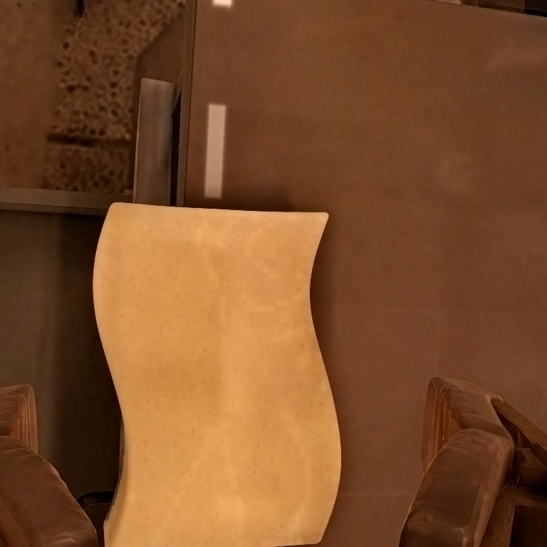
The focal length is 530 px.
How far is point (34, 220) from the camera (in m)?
0.65
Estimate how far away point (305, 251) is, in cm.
16.9
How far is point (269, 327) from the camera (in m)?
0.17
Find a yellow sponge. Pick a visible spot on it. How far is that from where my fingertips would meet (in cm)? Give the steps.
Where the fingertips would meet: pixel (228, 405), depth ≈ 14.8 cm
Yellow sponge: pixel (214, 456), depth ≈ 16.7 cm
Forward = object depth - fingertip depth = 16.7 - 14.8 = 1.9 cm
Right of the fingertips ≈ -0.4 cm
Down from the fingertips ≈ 2.1 cm
Distance = sqrt(forward^2 + right^2 + down^2) = sqrt(1.9^2 + (-0.4)^2 + 2.1^2) = 2.9 cm
